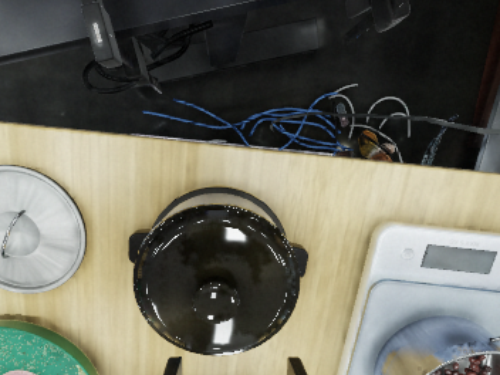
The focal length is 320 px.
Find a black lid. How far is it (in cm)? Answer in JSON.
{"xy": [206, 260], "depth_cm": 21.6}
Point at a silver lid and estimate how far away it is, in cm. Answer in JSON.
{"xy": [7, 223], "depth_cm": 28.4}
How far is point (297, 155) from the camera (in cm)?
27.4
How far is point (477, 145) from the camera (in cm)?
105.4
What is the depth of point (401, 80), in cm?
99.8
